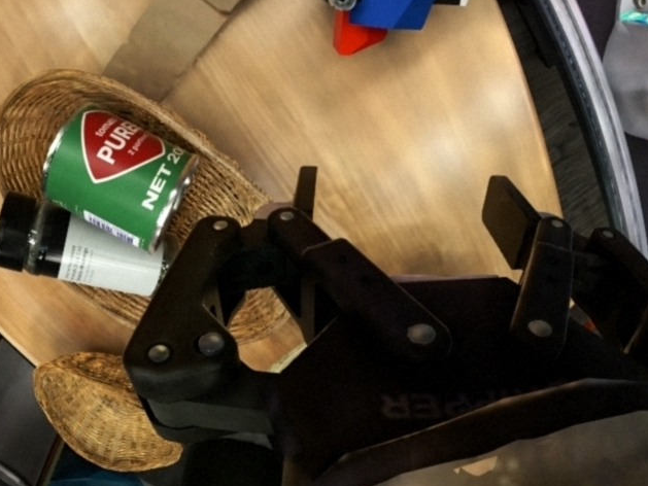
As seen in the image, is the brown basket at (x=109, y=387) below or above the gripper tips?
below
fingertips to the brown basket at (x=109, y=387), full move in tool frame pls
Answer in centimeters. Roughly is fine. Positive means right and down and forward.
(-21, 19, 2)
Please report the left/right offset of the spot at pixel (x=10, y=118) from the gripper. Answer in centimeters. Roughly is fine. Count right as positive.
-22
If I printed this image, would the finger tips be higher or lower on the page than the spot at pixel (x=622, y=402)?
higher
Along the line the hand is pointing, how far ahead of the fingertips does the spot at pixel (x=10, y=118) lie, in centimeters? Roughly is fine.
4
